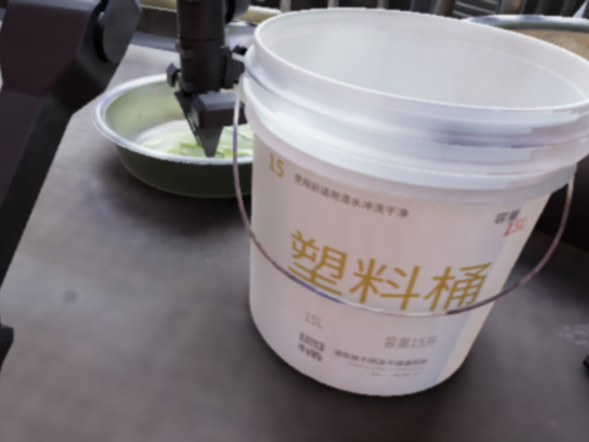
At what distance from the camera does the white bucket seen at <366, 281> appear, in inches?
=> 15.6
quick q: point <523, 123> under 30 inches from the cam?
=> Yes.
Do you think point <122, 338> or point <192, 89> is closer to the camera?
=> point <122, 338>
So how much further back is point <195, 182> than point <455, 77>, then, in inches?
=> 5.2
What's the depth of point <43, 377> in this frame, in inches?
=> 17.7
